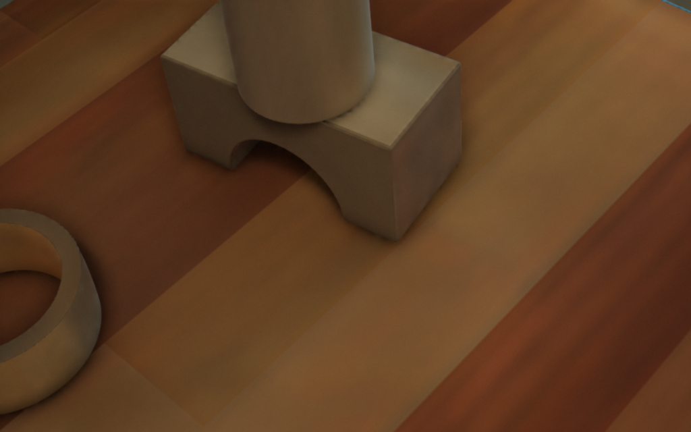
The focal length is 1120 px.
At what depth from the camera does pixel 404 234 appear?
245mm

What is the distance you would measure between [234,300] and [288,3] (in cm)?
6.7

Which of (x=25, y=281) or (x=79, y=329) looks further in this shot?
(x=25, y=281)

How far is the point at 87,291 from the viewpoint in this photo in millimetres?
225

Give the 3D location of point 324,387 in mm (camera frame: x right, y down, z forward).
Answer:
(-4, 34, 221)

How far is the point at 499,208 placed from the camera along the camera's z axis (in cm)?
24.7

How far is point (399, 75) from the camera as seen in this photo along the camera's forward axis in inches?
9.17

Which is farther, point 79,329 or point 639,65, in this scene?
point 639,65

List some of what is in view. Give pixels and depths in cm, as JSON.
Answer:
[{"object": "pale wooden ring", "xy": [26, 385], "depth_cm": 21.8}]

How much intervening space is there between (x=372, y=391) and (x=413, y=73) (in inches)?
2.61

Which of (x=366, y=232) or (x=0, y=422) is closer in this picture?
(x=0, y=422)

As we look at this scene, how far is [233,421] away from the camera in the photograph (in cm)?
21.7

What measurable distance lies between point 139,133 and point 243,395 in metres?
0.081

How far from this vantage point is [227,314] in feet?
0.769

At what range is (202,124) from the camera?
0.830 feet

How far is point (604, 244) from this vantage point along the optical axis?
0.239 m

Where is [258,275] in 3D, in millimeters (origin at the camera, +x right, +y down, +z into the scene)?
(-19, 13, 240)
